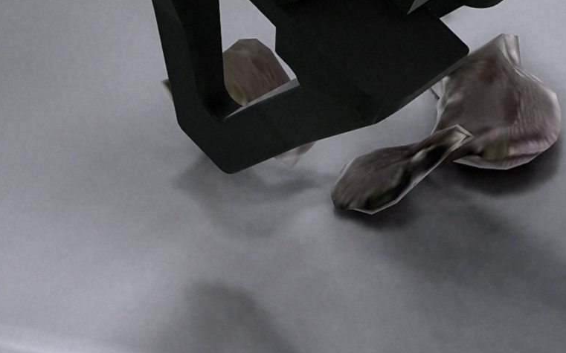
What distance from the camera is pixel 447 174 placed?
0.379 m

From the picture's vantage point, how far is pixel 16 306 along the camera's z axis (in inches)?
13.92

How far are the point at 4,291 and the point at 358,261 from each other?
0.066 m

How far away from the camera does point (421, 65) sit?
0.921 ft

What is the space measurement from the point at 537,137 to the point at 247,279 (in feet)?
0.214

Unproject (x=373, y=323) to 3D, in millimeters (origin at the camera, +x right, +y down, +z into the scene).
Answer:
(16, 27, 346)

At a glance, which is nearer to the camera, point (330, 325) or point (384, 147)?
point (330, 325)

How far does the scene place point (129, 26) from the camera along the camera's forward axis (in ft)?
1.398

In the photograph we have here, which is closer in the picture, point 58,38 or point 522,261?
point 522,261

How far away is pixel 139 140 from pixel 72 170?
16mm

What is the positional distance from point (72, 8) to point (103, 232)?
0.081m

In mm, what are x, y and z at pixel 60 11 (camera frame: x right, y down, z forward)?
(-50, -37, 432)

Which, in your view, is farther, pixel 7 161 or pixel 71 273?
pixel 7 161

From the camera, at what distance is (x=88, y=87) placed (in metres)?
0.408

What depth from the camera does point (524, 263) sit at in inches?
14.04

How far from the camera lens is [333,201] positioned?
0.370 metres

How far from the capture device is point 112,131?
395mm
